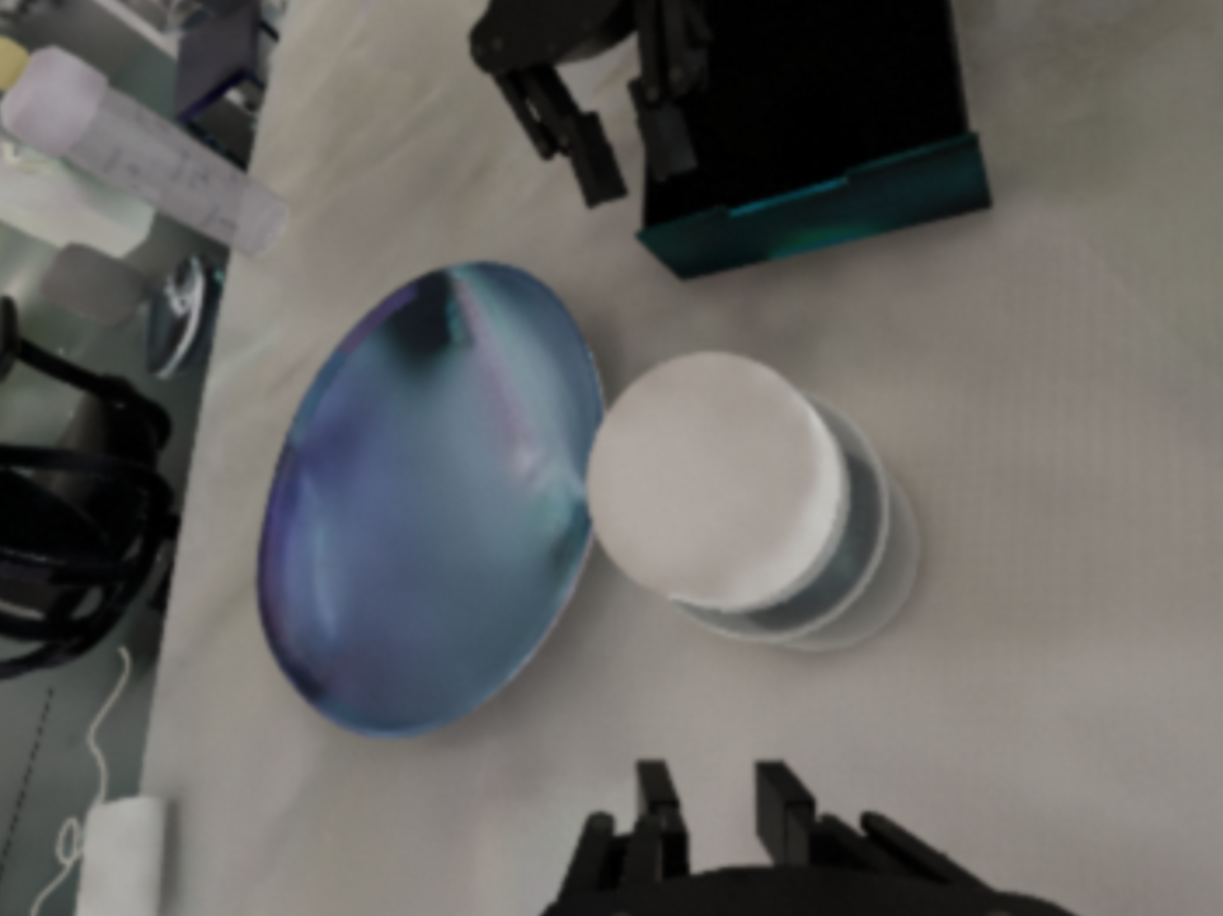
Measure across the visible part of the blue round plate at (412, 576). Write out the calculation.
Physical size ~ 24.9 cm
Edges: (357, 734), (512, 268)
Size in pixels = sqrt((512 - 357)**2 + (734 - 268)**2) = 491 px
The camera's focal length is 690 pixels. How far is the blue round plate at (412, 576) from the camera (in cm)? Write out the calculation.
Depth = focal length * physical size / size in pixels = 690 * 24.9 / 491 = 35.0 cm
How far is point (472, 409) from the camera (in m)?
0.391
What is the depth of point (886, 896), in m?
0.114
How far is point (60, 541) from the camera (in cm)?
128.4
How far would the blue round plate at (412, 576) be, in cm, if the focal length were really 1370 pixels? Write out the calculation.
Depth = focal length * physical size / size in pixels = 1370 * 24.9 / 491 = 69.5 cm
